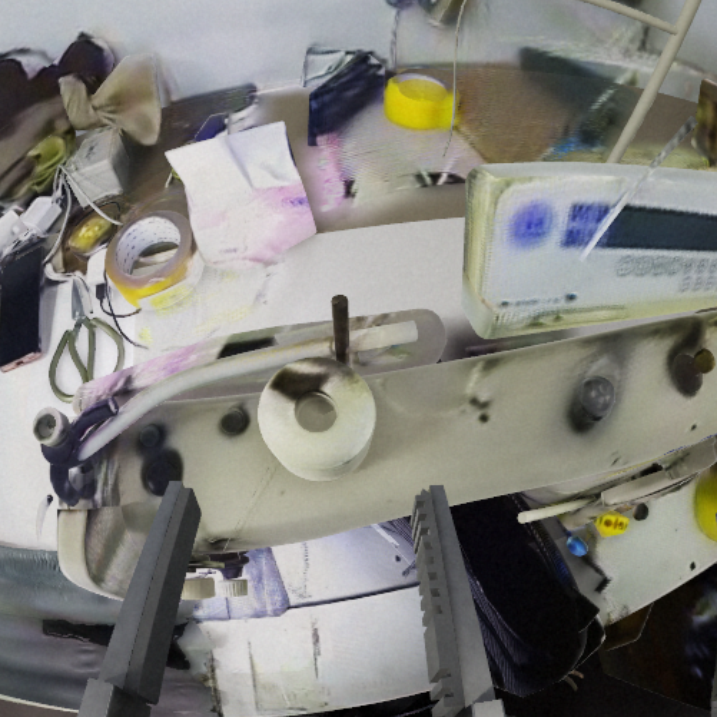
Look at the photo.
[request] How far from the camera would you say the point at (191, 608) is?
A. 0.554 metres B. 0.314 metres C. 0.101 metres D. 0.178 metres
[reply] B
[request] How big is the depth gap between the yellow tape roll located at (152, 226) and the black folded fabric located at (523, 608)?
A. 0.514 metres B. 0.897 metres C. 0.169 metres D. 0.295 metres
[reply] C
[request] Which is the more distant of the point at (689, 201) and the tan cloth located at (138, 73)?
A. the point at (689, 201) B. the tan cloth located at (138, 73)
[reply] B
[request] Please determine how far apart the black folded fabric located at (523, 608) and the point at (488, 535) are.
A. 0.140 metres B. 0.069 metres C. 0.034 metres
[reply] B
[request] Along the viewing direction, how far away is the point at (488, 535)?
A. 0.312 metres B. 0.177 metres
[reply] A
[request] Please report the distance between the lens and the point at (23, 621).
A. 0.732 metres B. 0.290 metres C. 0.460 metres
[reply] B
